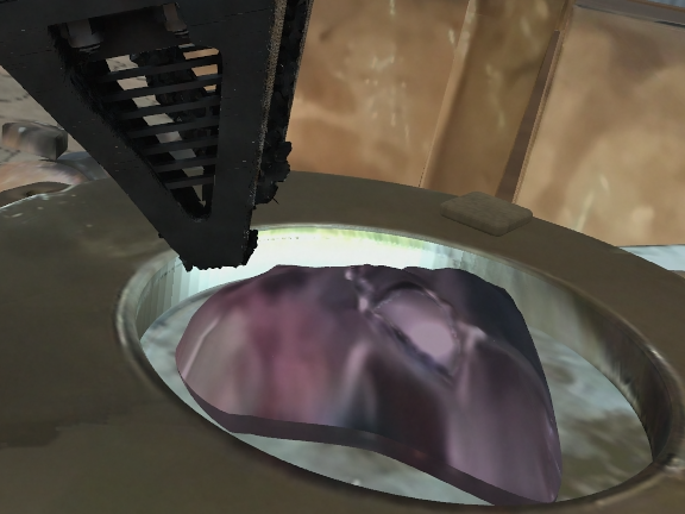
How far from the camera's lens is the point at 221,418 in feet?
0.86

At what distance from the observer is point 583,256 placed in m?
0.39

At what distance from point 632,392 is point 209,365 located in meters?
0.15

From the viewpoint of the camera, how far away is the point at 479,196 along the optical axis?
42.6 centimetres

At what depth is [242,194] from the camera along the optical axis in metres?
0.21

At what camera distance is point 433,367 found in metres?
0.28

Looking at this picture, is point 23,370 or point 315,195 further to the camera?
point 315,195

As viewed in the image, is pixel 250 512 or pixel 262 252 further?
pixel 262 252

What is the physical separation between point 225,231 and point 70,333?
0.07m

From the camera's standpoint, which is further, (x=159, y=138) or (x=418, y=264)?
(x=159, y=138)

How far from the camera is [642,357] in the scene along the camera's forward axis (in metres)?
0.31

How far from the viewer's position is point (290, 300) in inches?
11.98

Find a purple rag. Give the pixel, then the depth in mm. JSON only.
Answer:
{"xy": [410, 344], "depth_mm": 293}

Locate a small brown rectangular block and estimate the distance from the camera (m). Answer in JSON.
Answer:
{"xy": [471, 212], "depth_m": 0.401}

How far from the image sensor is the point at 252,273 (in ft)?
1.19

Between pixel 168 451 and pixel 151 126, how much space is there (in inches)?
3.11

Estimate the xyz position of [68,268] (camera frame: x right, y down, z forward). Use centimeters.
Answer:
(-9.2, 0.4, 29.4)

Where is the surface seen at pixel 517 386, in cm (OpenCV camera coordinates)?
(5.6, 4.1, 27.5)

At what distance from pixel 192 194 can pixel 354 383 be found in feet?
0.29
